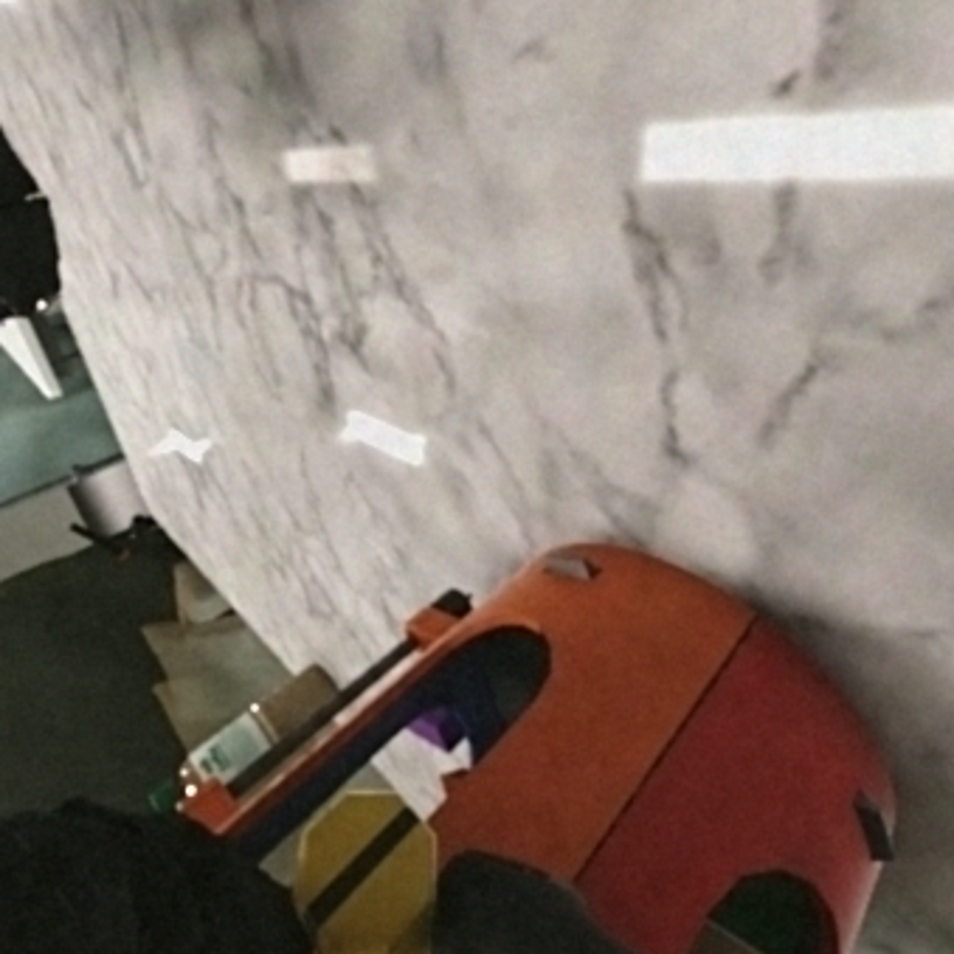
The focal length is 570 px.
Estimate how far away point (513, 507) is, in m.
0.235
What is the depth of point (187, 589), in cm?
98.0
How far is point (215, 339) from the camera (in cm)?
40.1
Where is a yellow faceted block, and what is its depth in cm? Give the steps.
Pixel: (370, 924)
Edge pixels: (296, 911), (432, 911)
Apparent size = 432 - 296 = 136 px
Physical size ≈ 1.5 cm
Depth = focal length · physical size / apparent size = 570 · 1.5 / 136 = 6.3 cm
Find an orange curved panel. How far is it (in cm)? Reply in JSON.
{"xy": [623, 628], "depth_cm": 16.4}
